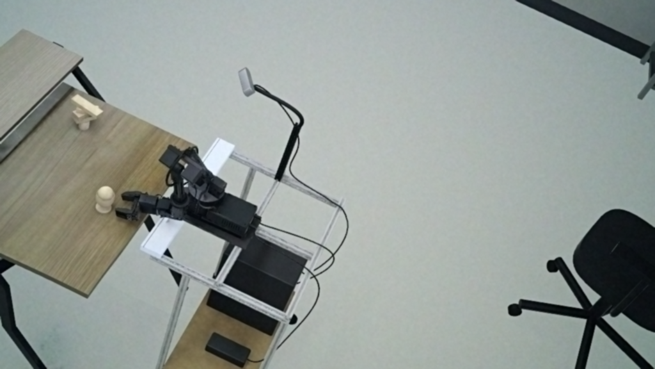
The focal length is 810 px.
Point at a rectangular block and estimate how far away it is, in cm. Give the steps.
Location: (82, 101)
Edges: (72, 97), (100, 115)
Size in the image = sqrt((100 - 72)^2 + (115 - 97)^2) = 33 px
Real size ≈ 9.8 cm
Distance from the camera = focal length * real size / size in the image = 810 * 9.8 / 33 = 240.5 cm
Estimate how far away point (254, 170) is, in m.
2.549
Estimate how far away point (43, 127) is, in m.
2.334
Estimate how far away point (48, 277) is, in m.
2.027
